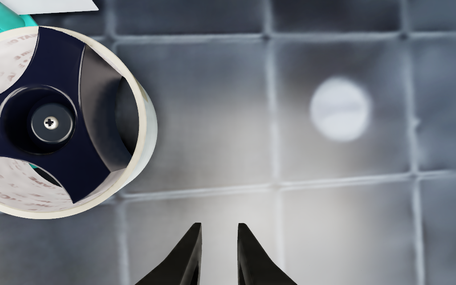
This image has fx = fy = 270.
Q1. To center the gripper on the teal black tape dispenser located at (47,98), go left or right?
A1. left

Q2. Which gripper-frame move puts the fingers right at point (103,157)?
A2. 5.1 cm to the left, 2.9 cm up, 1.6 cm forward

Q3. Left of the end effector or right of it, where's point (306,225)?
A3. right

Q4. what depth is the teal black tape dispenser located at (47,98) at
A4. approx. 13.0 cm

Q5. Point (182,139): how far in front of the fingers, along the direction the hand points?
A5. approx. 7.2 cm

Q6. in my own camera frame should I move up or down so I'm pointing straight at the teal black tape dispenser located at (47,98)
A6. up

Q7. Tell me the sideways distance I'd have to cover to line up with point (182,139).
A7. 2.6 cm to the left

Q8. Along the viewing direction, how far away is point (306,225)?
A8. approx. 18.3 cm

